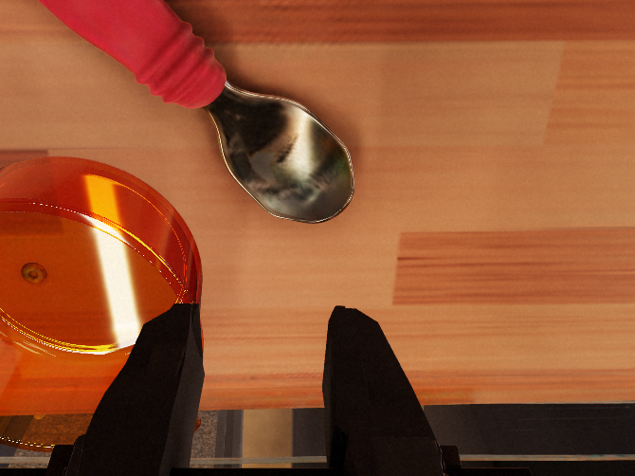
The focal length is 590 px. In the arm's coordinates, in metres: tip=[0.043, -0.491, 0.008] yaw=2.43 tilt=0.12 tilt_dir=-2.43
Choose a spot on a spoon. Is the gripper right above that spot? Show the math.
Spoon: pixel (147, 34)
Spot straight below the gripper: (258, 224)
Offset right in the picture ~ -0.027 m
Offset up in the picture ~ 0.063 m
Picture right, in the arm's axes = (cos(yaw), sin(yaw)) = (cos(2.43), sin(2.43)) = (-0.757, 0.653)
Picture up, in the arm's axes = (-sin(yaw), cos(yaw)) = (-0.653, -0.757)
Move = offset right * picture right + offset up * picture up = -0.027 * (-0.757, 0.653) + 0.063 * (-0.653, -0.757) = (-0.021, -0.065) m
Goal = tip + move = (0.043, -0.491) + (-0.021, -0.065) = (0.022, -0.556) m
Distance to move = sqrt((-0.021)**2 + (-0.065)**2) = 0.068 m
Lined up (within 0.02 m)? 0.068 >= 0.02, so no
